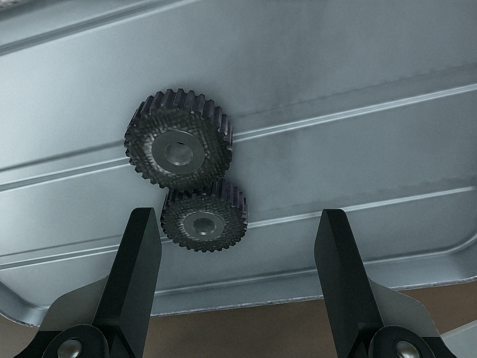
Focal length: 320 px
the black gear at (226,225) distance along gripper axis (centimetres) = 0.7
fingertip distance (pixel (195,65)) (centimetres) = 5.1
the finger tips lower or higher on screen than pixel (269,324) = higher
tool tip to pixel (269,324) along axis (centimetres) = 2.4
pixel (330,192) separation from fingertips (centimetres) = 3.9
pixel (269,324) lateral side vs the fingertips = right
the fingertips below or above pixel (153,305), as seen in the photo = above
